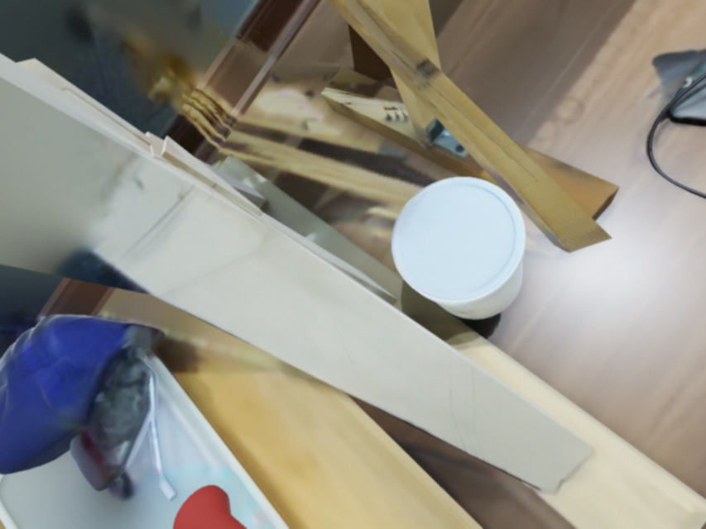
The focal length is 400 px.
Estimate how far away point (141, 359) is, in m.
0.29
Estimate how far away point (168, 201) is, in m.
0.17
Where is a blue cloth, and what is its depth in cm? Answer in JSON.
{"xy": [28, 427], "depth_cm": 26.4}
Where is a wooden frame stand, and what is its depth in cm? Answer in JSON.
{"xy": [430, 133], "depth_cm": 45.0}
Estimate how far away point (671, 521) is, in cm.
32.0
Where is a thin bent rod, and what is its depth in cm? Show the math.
Location: (168, 486)
Edges: (148, 424), (170, 501)
Size in pixels = √((170 - 148)² + (501 - 424)²) = 80 px
True size ≈ 5.2 cm
Distance = focal length · true size / size in pixels = 400 · 5.2 / 80 = 26.0 cm
